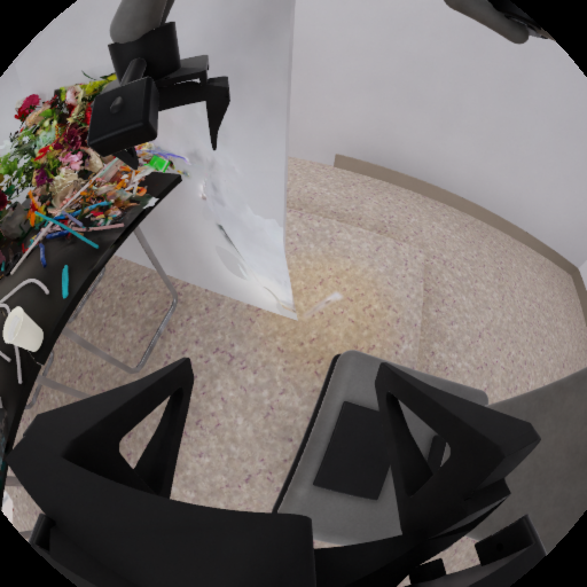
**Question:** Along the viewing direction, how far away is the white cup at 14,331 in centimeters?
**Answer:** approximately 20.4 cm

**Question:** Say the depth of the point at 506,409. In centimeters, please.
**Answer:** approximately 18.1 cm

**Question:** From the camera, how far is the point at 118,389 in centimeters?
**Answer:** approximately 6.2 cm

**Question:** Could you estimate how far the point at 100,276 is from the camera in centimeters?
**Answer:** approximately 86.3 cm

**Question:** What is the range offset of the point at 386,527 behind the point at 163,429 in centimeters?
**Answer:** approximately 26.3 cm

